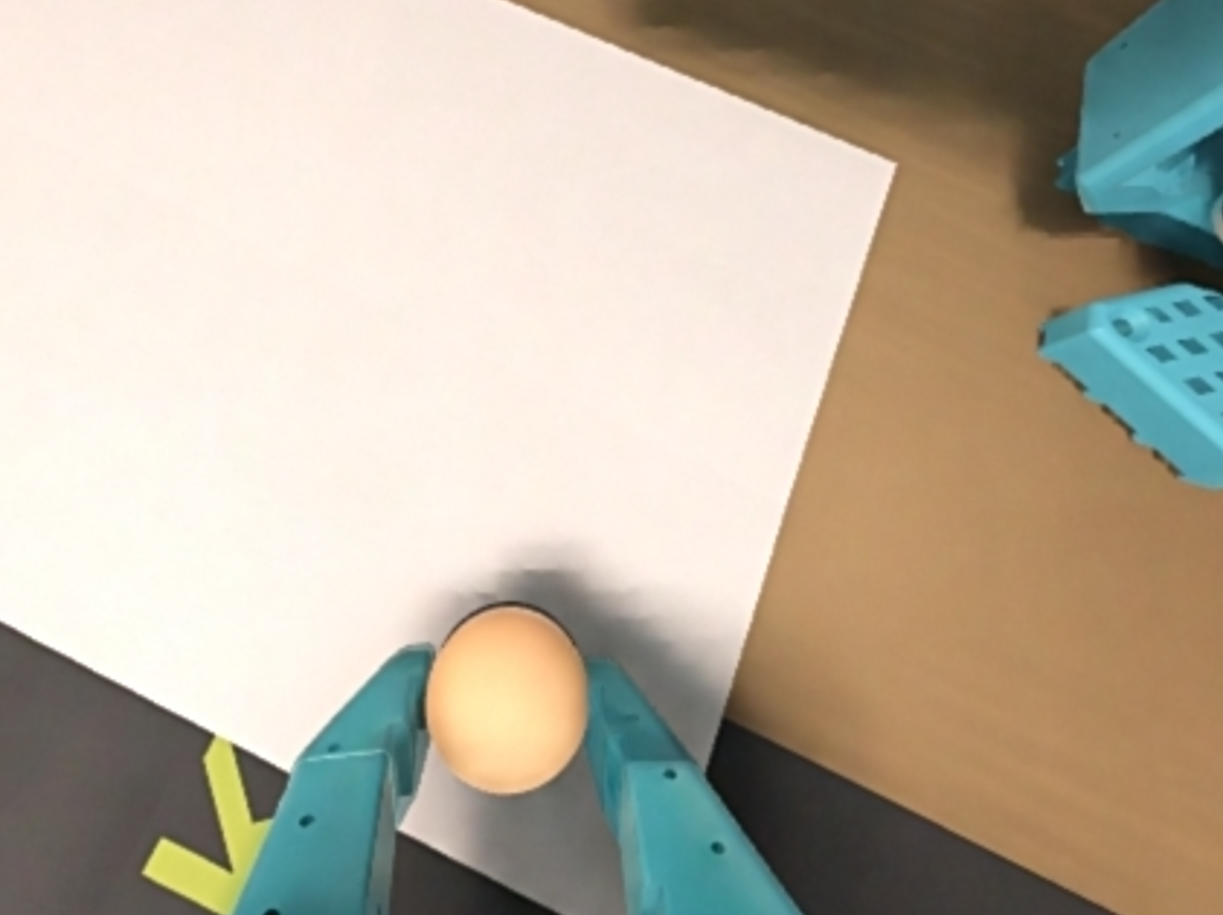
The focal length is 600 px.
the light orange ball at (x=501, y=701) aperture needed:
2 centimeters
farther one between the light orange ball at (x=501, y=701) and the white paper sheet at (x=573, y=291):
the white paper sheet
